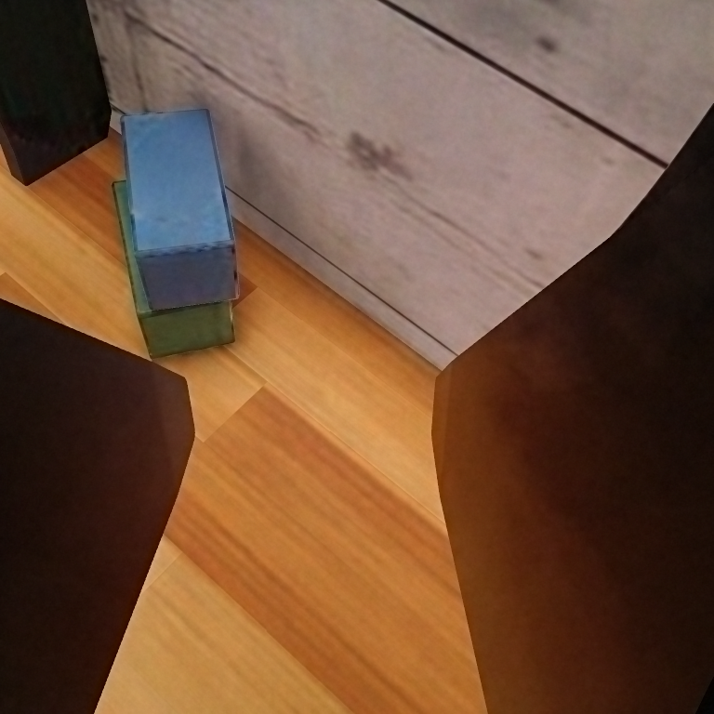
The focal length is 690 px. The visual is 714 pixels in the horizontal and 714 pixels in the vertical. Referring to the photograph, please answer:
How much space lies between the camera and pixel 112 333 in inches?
9.84

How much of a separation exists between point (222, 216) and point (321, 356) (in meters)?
0.068

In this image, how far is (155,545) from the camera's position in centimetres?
9.2

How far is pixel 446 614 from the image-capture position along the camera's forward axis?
0.695 ft

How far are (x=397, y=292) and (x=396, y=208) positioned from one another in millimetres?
37

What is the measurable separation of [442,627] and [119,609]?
0.492 ft

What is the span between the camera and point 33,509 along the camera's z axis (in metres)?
0.060

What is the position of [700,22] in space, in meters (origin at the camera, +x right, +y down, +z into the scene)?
(0.061, -0.059, 0.122)

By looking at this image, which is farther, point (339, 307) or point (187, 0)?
point (339, 307)

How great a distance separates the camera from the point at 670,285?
3.2 centimetres

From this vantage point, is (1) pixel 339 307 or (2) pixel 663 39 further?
(1) pixel 339 307

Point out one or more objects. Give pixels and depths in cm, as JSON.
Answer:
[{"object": "blue block", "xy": [167, 237], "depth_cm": 20.1}]

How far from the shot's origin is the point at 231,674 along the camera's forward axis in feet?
0.648

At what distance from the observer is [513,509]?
6.1cm

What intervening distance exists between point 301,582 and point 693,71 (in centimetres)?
16.8

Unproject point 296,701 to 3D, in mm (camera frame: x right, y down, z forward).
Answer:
(-17, 97, 196)

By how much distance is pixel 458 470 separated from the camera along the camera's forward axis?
3.37 inches

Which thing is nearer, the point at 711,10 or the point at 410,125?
the point at 711,10
